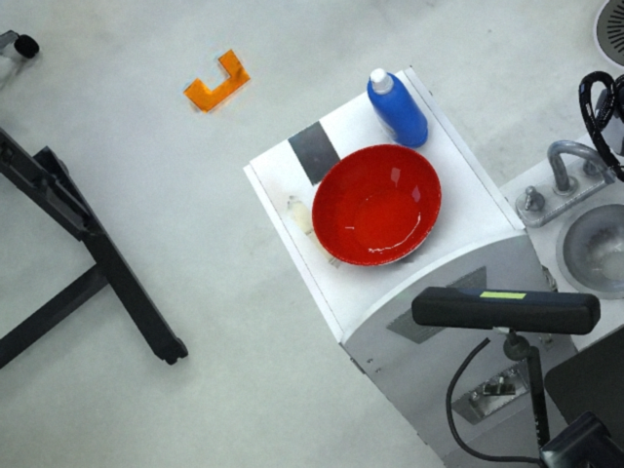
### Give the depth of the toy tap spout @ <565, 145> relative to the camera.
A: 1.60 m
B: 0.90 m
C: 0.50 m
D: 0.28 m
A: 1.60 m

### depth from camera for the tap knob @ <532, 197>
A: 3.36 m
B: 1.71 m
B: 1.71 m

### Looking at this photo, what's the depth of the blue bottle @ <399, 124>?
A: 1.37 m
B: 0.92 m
A: 1.37 m

